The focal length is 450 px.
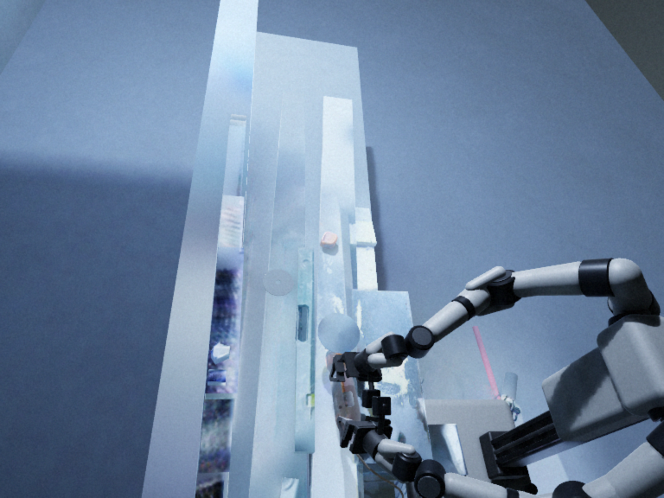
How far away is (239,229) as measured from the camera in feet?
3.333

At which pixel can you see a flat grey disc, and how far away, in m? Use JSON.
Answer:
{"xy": [273, 289], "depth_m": 1.385}

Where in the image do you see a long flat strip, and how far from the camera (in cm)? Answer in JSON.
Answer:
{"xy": [230, 277], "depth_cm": 91.3}

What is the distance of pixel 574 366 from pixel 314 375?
2.233 feet

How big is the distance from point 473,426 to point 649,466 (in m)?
1.080

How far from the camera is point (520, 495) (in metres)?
0.907

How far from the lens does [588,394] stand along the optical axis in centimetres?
112.8

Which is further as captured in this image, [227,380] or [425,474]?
[425,474]

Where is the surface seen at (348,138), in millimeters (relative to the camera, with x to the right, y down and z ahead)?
(69, -454, 1873)

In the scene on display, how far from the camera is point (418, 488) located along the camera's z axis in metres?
0.940

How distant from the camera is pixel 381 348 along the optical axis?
1106 millimetres

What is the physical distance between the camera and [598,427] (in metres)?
1.108

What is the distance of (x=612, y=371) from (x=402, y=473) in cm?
52.5

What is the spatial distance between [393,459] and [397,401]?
249 millimetres

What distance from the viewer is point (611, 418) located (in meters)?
1.062

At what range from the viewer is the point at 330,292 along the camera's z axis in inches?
55.95

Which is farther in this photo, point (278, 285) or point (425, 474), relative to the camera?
point (278, 285)

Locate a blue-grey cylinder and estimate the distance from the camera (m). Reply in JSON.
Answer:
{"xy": [507, 382], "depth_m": 2.155}

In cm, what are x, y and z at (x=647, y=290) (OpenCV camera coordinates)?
(70.4, 9.2, 101.6)

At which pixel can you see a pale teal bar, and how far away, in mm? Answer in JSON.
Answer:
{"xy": [303, 355], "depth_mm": 1259}
